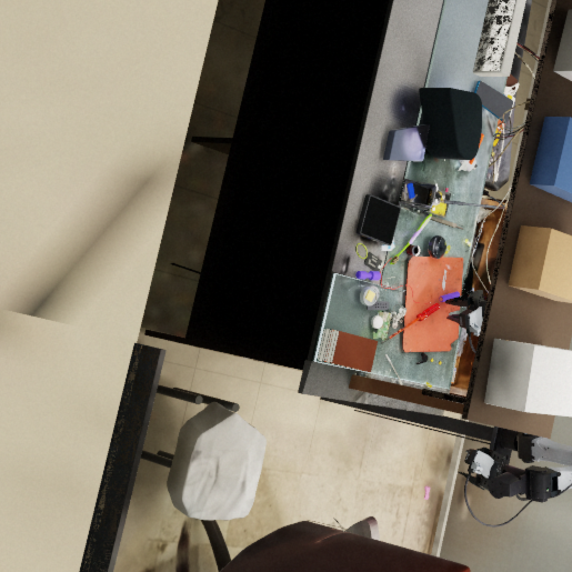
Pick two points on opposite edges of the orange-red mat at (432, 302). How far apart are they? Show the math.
Physical size ≈ 26.3 cm
Opposite edges: (429, 351), (435, 259)
Size in pixels = √((435 - 429)² + (351 - 259)²) = 92 px
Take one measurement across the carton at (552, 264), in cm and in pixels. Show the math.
Physical size ≈ 16.6 cm
Opposite edges: (546, 297), (560, 231)
Size in pixels = √((560 - 546)² + (297 - 231)²) = 67 px
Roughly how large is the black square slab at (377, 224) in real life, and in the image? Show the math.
Physical size ≈ 11.3 cm
Opposite edges: (373, 239), (384, 200)
Size in pixels = √((384 - 373)² + (239 - 200)²) = 41 px
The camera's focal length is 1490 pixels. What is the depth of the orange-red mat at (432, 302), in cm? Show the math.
Distance from the camera = focal length × physical size / size in pixels = 1490 × 26.3 / 92 = 425.9 cm
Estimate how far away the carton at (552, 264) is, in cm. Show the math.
Distance from the camera = focal length × physical size / size in pixels = 1490 × 16.6 / 67 = 369.2 cm
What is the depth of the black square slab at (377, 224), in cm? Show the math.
Distance from the camera = focal length × physical size / size in pixels = 1490 × 11.3 / 41 = 410.7 cm
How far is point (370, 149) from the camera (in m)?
4.039
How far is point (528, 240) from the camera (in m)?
3.535
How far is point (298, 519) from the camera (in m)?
5.002
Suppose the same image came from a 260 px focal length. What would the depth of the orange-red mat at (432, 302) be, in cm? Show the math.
Distance from the camera = focal length × physical size / size in pixels = 260 × 26.3 / 92 = 74.3 cm
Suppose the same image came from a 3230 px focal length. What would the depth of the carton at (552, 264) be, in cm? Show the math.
Distance from the camera = focal length × physical size / size in pixels = 3230 × 16.6 / 67 = 800.3 cm
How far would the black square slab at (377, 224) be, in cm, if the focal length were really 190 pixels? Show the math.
Distance from the camera = focal length × physical size / size in pixels = 190 × 11.3 / 41 = 52.4 cm
